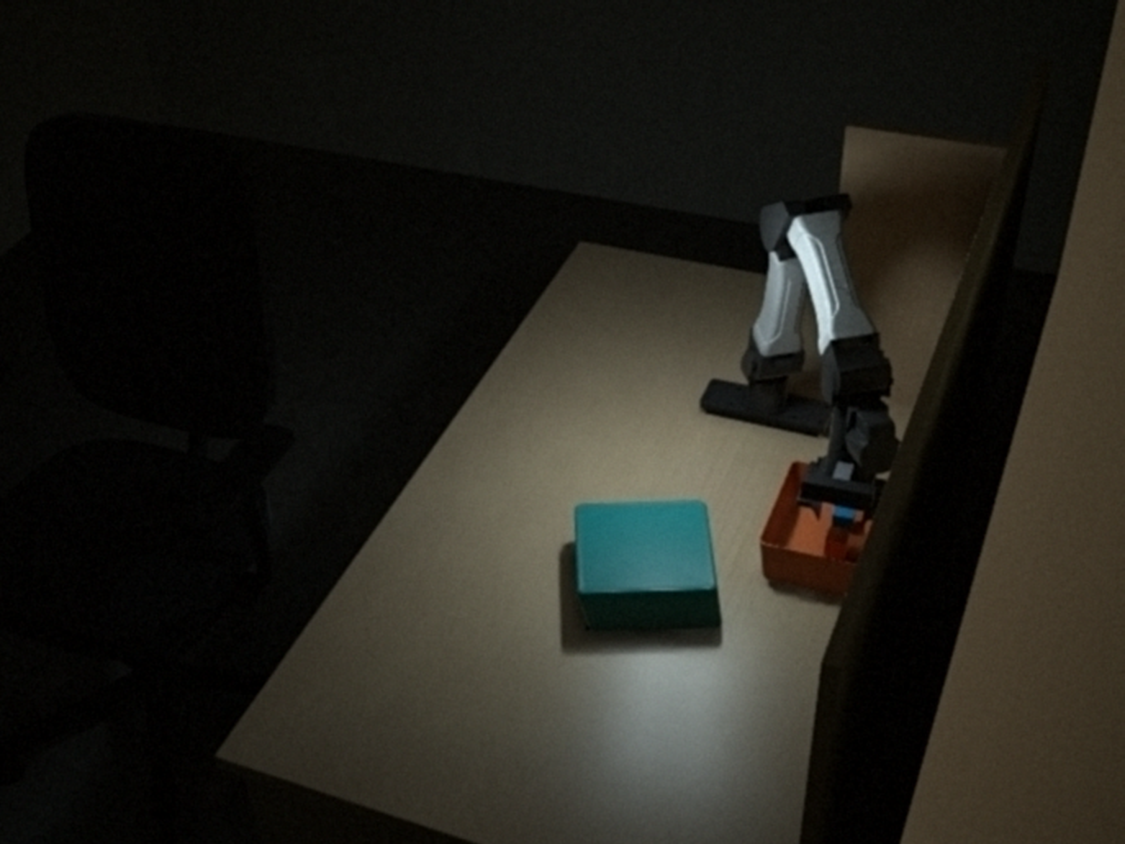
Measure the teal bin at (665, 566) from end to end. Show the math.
Actual size ~ 18.3 cm
Endpoints: (576, 567), (713, 563)
Size in pixels = sqrt((713 - 576)**2 + (567 - 563)**2) = 137 px
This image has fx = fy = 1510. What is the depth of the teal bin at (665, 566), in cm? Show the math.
Depth = focal length * actual size / size in pixels = 1510 * 18.3 / 137 = 201.7 cm
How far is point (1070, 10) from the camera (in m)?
3.494
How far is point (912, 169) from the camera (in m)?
2.118
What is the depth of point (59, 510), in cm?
269.3
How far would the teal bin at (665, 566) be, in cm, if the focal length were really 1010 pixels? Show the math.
Depth = focal length * actual size / size in pixels = 1010 * 18.3 / 137 = 134.9 cm
